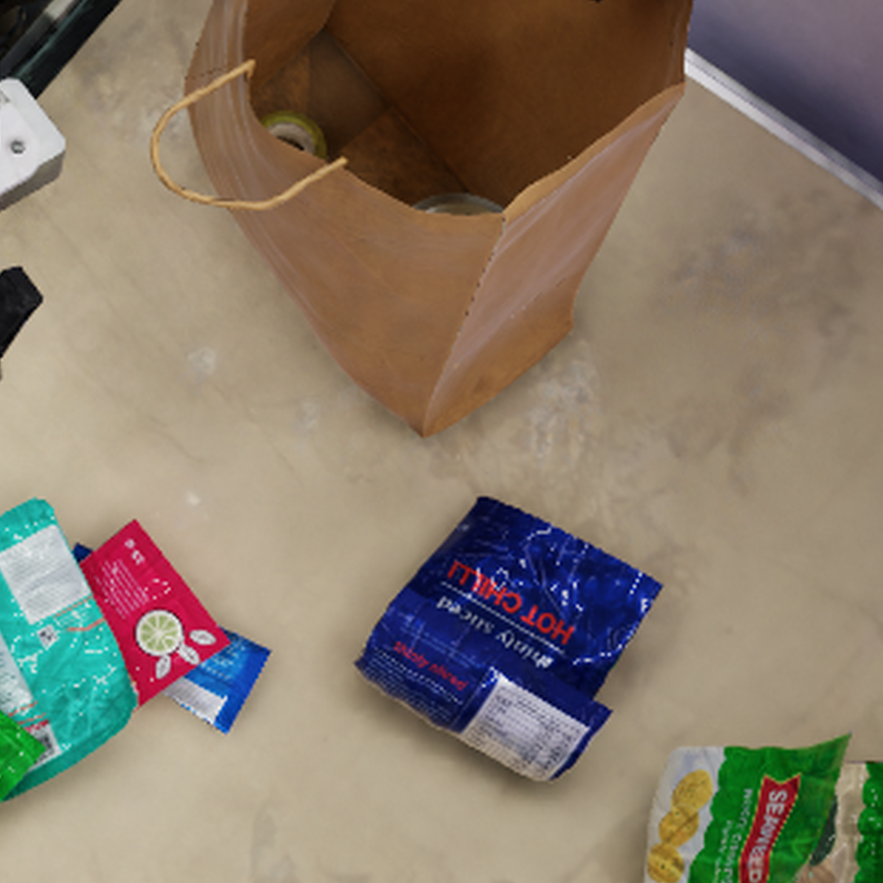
> Depth reading at the small blue snack packet at x=228, y=688? (in feet) A rough figure will do.
5
> depth of the dark blue chilli chip bag at x=518, y=637
(in feet) A rough figure will do.
5
> How about the dark blue chilli chip bag at x=518, y=637, does it exceed 0.2 feet across? (Y/N)
Y
> Range to the small red packet at x=163, y=603? (in feet) A rough figure will do.
5
